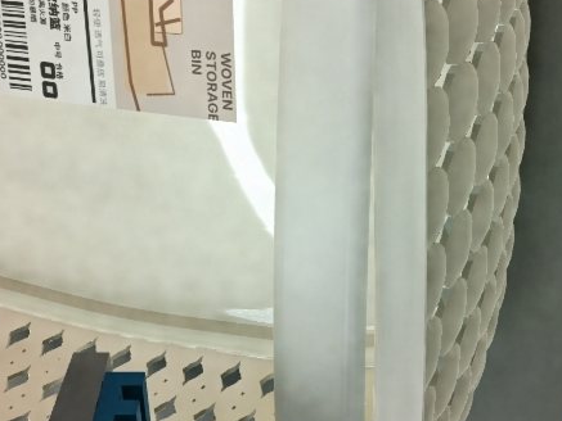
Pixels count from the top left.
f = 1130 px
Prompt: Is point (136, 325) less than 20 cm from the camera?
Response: No

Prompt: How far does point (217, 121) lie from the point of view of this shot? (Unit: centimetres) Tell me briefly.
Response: 29.8 cm.

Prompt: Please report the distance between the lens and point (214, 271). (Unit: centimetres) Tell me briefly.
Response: Close to 32.1 cm.

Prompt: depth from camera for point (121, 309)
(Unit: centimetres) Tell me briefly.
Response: Maybe 34.2 cm.

